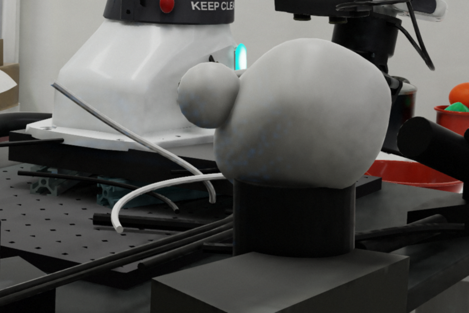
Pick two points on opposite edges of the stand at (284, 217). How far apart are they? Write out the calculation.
Actual span ≈ 7.8 cm
Edge pixels: (233, 217), (355, 219)
Span in the image = sqrt((355 - 233)^2 + (219 - 217)^2) = 122 px
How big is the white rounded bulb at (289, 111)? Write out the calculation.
Actual span ≈ 13.3 cm
Edge pixels: (179, 107), (389, 116)
Span in the image = sqrt((389 - 179)^2 + (116 - 107)^2) = 210 px
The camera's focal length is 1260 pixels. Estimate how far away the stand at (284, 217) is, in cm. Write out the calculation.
Depth = focal length * actual span / span in the image = 1260 * 7.8 / 122 = 80.6 cm
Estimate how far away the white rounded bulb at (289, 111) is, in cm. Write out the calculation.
Depth = focal length * actual span / span in the image = 1260 * 13.3 / 210 = 79.8 cm
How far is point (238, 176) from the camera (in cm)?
81.1
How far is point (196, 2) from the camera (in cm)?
114.9
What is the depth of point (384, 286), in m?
0.779
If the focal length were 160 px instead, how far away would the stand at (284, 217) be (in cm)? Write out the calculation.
Depth = focal length * actual span / span in the image = 160 * 7.8 / 122 = 10.2 cm
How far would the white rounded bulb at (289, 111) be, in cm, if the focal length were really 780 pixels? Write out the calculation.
Depth = focal length * actual span / span in the image = 780 * 13.3 / 210 = 49.4 cm
